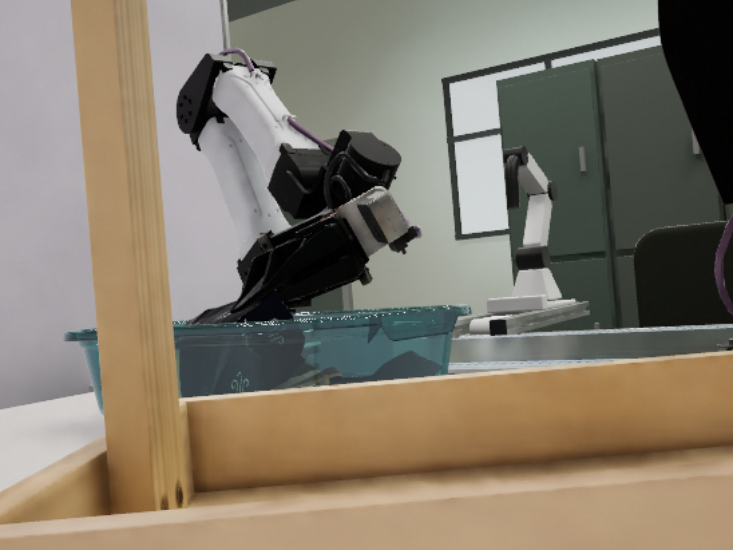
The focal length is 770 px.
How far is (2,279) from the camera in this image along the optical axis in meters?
0.993

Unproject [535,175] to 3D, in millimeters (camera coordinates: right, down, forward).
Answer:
(366, -214, 1651)

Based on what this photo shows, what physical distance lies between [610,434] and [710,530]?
0.229 metres

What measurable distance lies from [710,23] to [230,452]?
31.3 centimetres

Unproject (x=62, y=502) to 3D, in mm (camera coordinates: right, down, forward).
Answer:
(-95, 71, 240)

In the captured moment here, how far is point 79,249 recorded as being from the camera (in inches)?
43.16

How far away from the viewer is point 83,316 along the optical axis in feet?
3.585

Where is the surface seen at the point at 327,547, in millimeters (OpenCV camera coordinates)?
(-9, 64, 179)

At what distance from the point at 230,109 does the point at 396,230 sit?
0.374 meters

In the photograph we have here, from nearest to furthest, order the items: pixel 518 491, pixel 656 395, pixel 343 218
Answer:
pixel 518 491, pixel 656 395, pixel 343 218

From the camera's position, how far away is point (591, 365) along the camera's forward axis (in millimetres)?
402

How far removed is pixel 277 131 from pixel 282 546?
753 millimetres

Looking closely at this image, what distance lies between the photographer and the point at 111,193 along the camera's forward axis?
10.82 inches

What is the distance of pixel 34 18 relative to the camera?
41.97 inches

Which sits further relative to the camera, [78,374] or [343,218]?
[78,374]

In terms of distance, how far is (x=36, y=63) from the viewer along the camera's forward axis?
1.063 m

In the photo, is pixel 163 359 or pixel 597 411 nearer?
pixel 163 359

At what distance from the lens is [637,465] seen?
0.378 metres

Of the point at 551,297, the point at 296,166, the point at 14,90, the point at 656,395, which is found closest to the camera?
the point at 656,395

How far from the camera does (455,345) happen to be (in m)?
1.164

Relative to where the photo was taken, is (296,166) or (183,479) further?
(296,166)

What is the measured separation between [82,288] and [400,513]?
1.005 meters

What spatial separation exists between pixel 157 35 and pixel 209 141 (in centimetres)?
35.7
